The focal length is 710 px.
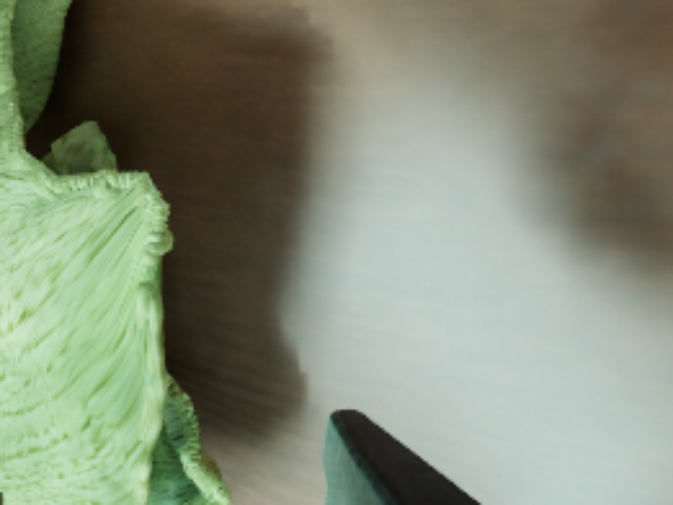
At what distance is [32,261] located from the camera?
0.129m

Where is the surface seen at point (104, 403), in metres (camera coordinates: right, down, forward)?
(-0.045, 0.031, 0.135)

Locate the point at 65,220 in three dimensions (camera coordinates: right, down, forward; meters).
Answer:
(-0.049, -0.005, 0.123)

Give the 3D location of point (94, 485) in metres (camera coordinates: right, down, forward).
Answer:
(-0.051, 0.054, 0.147)

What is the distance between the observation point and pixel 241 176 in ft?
0.498

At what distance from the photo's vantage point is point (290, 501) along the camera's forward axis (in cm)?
18.1

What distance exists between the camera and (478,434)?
0.140 m

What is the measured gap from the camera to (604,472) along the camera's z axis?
12.6 centimetres

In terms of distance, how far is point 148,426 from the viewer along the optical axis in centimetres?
13.4

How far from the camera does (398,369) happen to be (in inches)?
5.75

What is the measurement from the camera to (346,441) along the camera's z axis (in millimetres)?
86

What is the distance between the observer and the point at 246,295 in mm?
164
